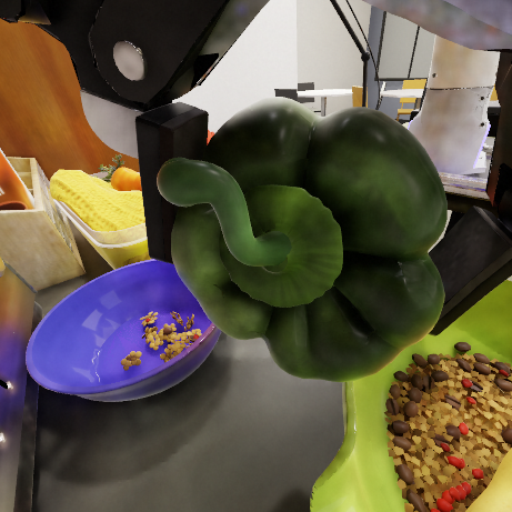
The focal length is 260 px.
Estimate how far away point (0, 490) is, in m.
0.115
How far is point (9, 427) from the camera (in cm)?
13.6
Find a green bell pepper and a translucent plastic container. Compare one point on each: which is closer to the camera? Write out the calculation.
Green bell pepper: pixel (307, 267), depth ≈ 6.2 cm
Translucent plastic container: pixel (114, 243), depth ≈ 25.6 cm
Comparison: 6.2 < 25.6
Answer: green bell pepper
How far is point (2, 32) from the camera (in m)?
0.373
